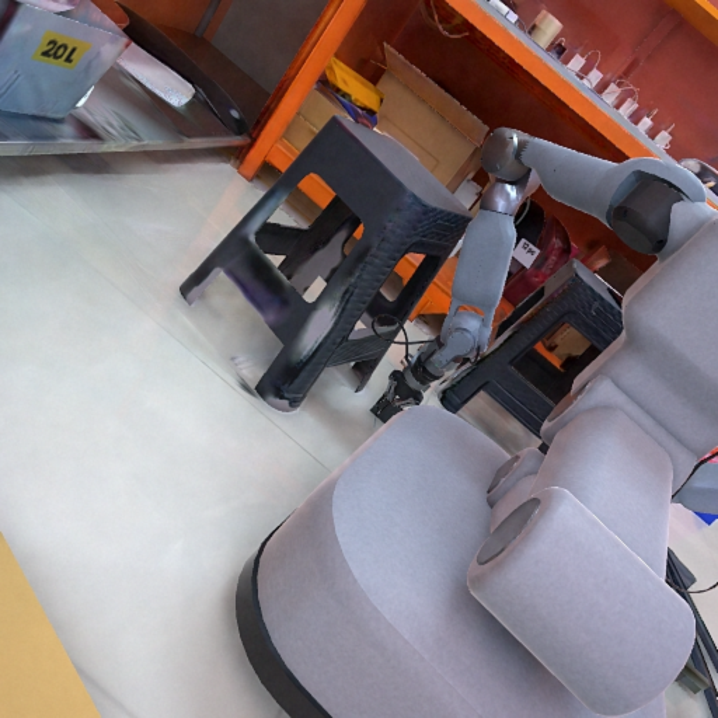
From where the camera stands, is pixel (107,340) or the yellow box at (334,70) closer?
pixel (107,340)
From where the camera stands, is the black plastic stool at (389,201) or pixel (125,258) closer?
black plastic stool at (389,201)
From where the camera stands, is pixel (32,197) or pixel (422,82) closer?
pixel (32,197)
